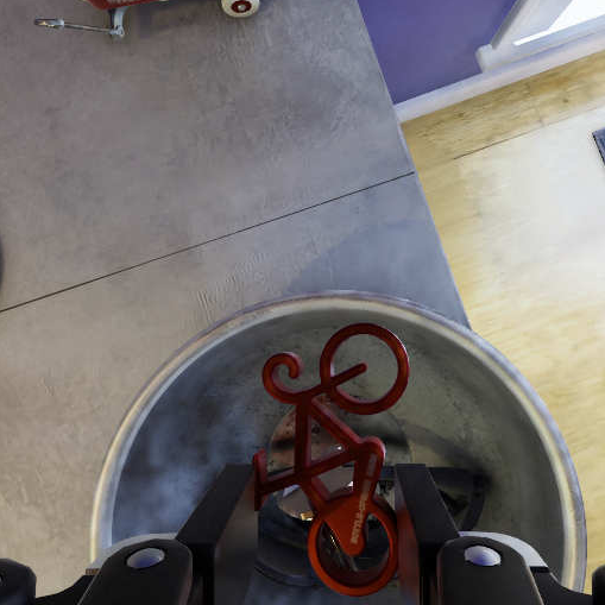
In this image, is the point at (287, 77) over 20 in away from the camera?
No.
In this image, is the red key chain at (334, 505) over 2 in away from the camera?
Yes.
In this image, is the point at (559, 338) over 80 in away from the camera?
No.
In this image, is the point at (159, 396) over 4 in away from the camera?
Yes.
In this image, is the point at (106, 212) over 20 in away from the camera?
No.
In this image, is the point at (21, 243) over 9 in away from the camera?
Yes.
